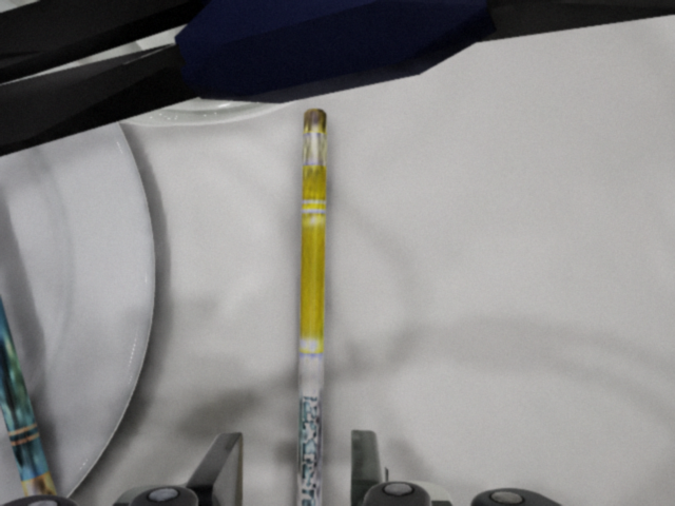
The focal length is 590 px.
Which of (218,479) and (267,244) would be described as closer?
(218,479)

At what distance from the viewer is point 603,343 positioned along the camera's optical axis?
0.181 m

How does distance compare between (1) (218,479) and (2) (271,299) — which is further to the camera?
(2) (271,299)

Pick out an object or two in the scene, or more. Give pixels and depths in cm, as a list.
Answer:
- yellow pencil [309, 171]: 17.4 cm

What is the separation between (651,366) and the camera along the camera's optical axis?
0.181 metres

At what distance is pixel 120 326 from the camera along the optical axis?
0.171 metres

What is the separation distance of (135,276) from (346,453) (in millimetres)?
82

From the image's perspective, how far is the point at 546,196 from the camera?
0.593 ft

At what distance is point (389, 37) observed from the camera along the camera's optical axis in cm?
4.1

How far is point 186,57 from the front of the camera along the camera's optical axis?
49 mm

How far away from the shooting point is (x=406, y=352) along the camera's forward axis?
0.181m

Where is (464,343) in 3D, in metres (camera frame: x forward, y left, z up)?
(0.181, -0.039, -0.028)

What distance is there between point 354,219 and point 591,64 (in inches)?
3.39

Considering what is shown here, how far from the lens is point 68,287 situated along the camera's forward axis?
0.574ft

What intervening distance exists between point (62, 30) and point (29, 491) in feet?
0.502

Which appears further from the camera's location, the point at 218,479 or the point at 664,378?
the point at 664,378

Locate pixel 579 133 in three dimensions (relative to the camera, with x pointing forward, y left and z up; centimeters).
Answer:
(18.1, -7.4, 3.6)

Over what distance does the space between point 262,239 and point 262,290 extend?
0.61 inches
